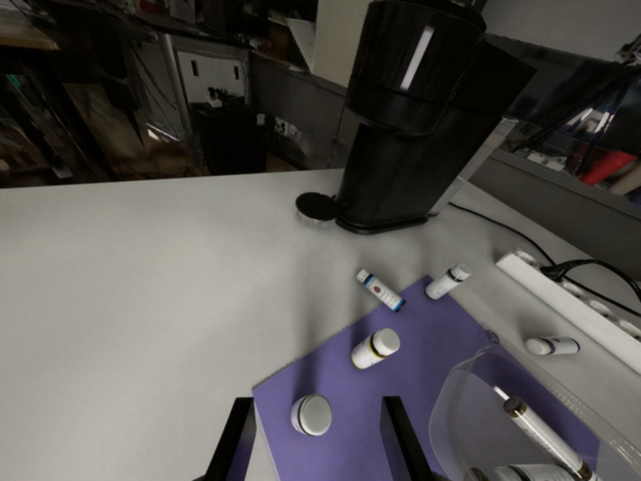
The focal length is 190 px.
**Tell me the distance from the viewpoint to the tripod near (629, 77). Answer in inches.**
32.1

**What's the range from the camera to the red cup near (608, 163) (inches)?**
34.5

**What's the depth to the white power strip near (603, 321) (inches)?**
12.7

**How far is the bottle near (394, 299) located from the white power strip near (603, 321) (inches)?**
15.1

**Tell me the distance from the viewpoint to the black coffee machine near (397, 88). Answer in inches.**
8.5

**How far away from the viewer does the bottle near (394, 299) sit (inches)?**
10.8

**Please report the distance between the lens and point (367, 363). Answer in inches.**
8.0

